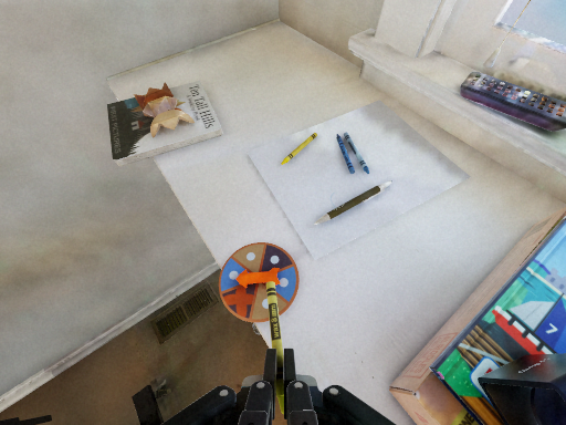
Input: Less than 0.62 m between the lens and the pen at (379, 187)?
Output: Yep
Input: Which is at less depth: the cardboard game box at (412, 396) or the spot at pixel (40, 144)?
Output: cardboard game box at (412, 396)
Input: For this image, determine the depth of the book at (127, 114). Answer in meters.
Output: 0.450
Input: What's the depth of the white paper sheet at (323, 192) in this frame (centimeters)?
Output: 36.6
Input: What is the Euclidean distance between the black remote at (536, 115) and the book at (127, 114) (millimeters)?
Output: 626
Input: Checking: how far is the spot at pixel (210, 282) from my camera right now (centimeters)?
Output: 138.8
